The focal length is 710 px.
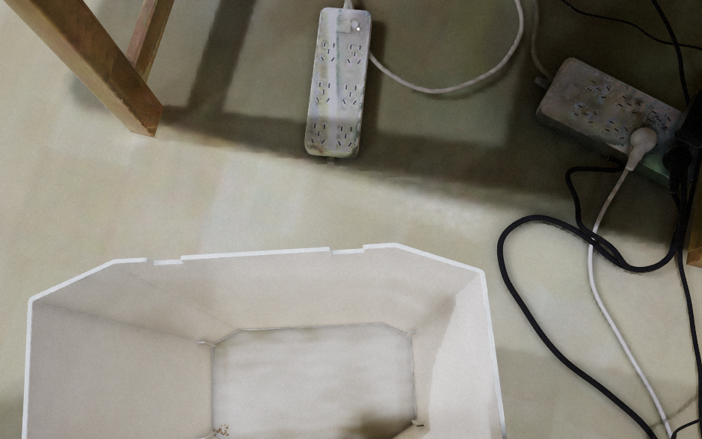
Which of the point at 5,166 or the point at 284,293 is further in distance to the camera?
the point at 5,166

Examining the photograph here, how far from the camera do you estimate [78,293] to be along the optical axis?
49.8cm

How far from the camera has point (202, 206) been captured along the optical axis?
96.4 centimetres

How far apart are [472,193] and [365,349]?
0.25 metres

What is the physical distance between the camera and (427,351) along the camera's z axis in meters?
0.76

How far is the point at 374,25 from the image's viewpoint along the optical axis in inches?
39.85

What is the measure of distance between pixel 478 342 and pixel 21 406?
67.9 centimetres

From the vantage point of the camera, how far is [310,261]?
503 mm

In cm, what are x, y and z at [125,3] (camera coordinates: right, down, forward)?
(-32.5, -31.1, 102.7)

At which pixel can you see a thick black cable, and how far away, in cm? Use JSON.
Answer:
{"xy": [507, 280], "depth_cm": 91.7}

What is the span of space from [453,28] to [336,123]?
8.78 inches

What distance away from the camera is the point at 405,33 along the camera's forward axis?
1.01m

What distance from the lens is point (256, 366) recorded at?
90.9cm

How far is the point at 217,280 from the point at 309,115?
445mm

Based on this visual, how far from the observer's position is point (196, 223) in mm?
959

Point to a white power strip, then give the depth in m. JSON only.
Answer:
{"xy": [593, 93], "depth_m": 0.950}

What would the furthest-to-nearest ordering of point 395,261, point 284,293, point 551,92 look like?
point 551,92, point 284,293, point 395,261

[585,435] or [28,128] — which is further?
[28,128]

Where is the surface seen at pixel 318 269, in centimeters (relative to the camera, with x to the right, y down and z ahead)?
(-2.5, 3.7, 53.5)
